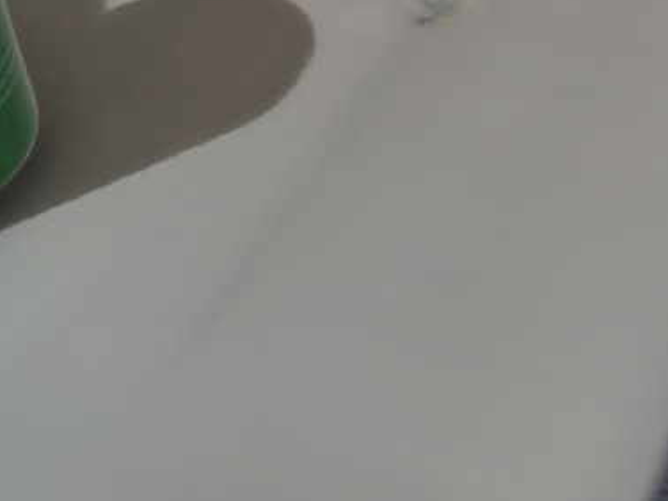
What's the camera's distance to the surface at (11, 155) in inches? A rough figure will do.
14 inches.
Tell me the distance between the camera and the surface at (0, 102). Give it in inches. A rough figure will do.
13 inches.
Compute the depth of the surface at (7, 68) in camera coordinates. Give it in inches. A rough figure will do.
13 inches.
Give the depth of the surface at (9, 61) relative to the camera. Give it in inches. A rough figure will do.
13 inches.
